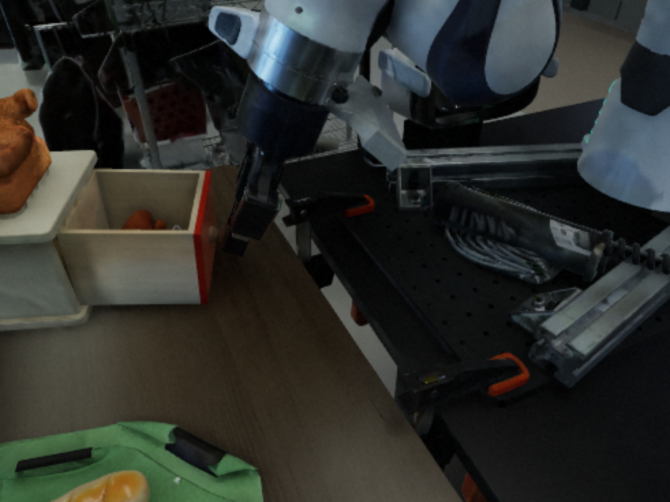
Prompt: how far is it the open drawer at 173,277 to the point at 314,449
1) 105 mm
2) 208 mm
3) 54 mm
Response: 2

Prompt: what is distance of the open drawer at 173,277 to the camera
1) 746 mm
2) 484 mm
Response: 2

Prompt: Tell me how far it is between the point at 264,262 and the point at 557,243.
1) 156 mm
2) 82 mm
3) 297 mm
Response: 3

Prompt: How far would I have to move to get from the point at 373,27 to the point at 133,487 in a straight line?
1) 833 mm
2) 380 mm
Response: 2

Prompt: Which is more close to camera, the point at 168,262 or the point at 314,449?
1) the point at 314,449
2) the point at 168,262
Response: 1

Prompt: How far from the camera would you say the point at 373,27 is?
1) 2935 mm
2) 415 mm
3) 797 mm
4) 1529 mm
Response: 2

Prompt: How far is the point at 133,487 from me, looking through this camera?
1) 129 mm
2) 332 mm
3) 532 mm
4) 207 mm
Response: 2

